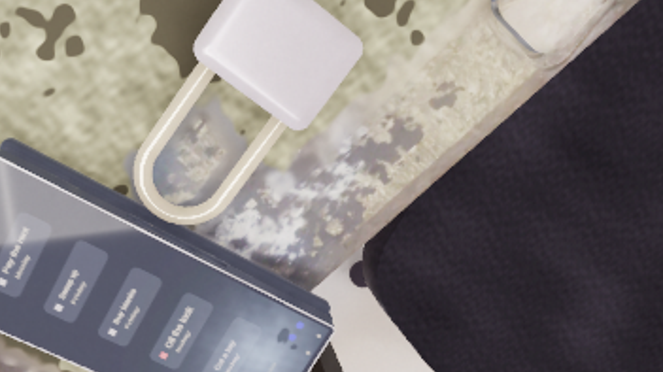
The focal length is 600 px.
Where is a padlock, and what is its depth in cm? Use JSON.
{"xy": [289, 53], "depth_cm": 24.0}
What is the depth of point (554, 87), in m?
0.700
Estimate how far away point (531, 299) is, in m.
0.787
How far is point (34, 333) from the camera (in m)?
0.268
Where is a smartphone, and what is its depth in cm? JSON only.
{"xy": [218, 369], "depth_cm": 28.3}
